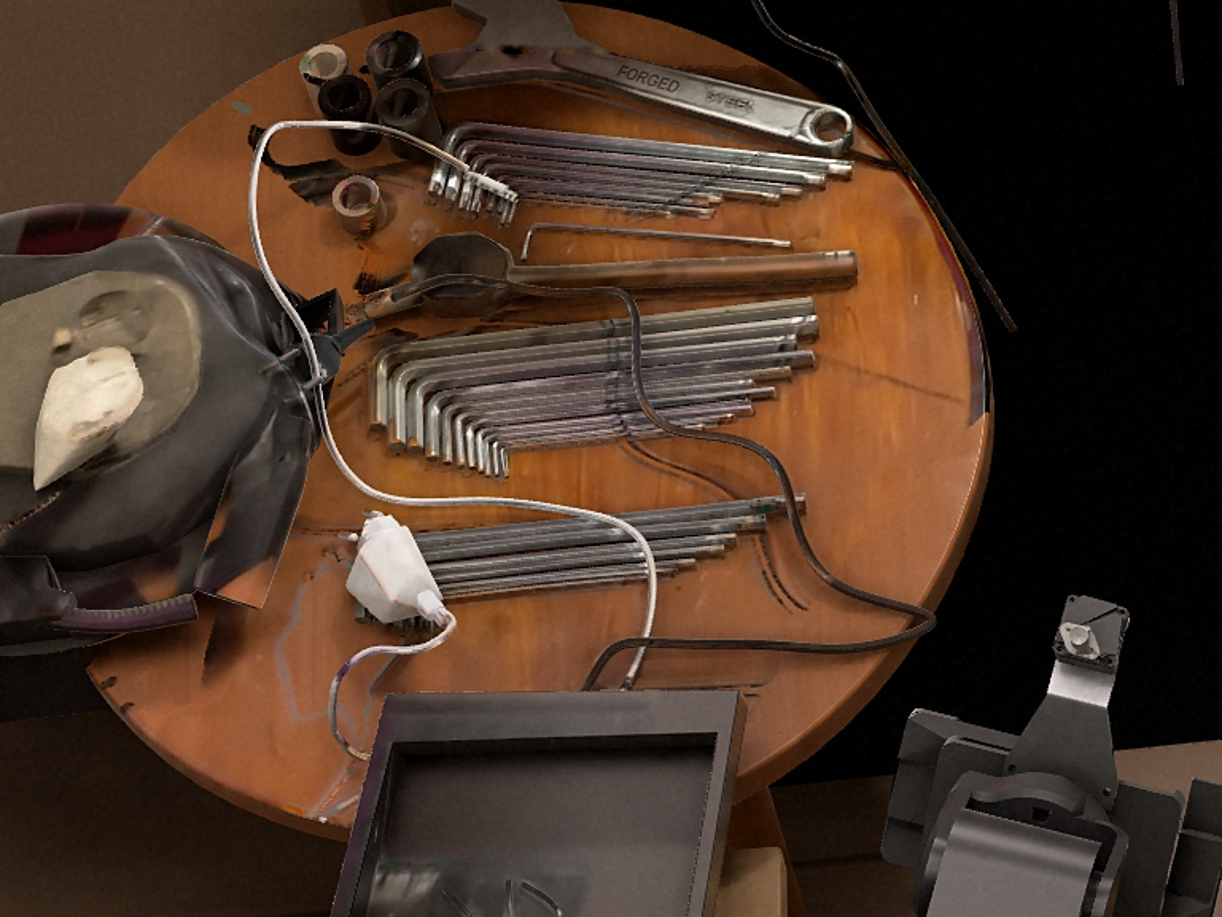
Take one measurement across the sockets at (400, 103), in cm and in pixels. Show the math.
Real size ≈ 3.4 cm
Opposite edges: (377, 95), (437, 117)
Size in pixels = √((437 - 377)² + (117 - 95)²) = 64 px
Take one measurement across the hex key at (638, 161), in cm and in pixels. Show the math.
Real size ≈ 20.0 cm
Opposite edges: (456, 150), (825, 173)
Size in pixels = √((825 - 456)² + (173 - 150)²) = 370 px
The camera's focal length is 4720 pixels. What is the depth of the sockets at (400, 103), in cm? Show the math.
Depth = focal length · real size / size in pixels = 4720 · 3.4 / 64 = 250.8 cm
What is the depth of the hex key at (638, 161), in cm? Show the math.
Depth = focal length · real size / size in pixels = 4720 · 20.0 / 370 = 255.1 cm
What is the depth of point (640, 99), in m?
2.515
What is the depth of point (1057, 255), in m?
2.872
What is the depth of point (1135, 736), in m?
2.705
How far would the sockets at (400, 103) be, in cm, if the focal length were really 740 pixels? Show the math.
Depth = focal length · real size / size in pixels = 740 · 3.4 / 64 = 39.3 cm
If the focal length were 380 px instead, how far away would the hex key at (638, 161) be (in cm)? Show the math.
Depth = focal length · real size / size in pixels = 380 · 20.0 / 370 = 20.5 cm
